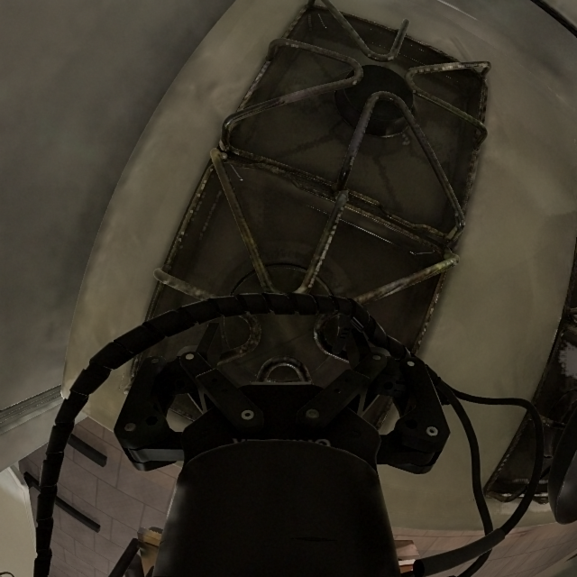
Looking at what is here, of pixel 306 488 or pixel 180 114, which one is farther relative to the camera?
pixel 180 114

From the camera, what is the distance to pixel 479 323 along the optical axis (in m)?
0.226

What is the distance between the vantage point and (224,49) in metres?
0.217

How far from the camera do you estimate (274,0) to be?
0.721 feet

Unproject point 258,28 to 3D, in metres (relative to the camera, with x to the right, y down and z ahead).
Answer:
(-0.031, -0.270, 0.223)

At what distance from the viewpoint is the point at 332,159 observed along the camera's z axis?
9.75 inches

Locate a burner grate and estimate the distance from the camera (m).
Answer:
(220, 160), 0.193 m

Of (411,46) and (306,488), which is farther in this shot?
(411,46)

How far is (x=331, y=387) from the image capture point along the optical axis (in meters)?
0.124

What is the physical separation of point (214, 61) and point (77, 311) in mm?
265

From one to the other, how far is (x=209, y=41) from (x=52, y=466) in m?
0.360

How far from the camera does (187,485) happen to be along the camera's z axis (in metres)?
0.068

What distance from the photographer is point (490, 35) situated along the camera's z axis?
203 mm

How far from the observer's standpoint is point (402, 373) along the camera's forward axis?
5.58 inches

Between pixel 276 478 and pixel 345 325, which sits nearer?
pixel 276 478

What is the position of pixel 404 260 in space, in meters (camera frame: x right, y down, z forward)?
(0.103, -0.025, 0.249)

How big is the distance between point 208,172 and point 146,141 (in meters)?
0.069

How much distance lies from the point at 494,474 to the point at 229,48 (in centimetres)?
53.0
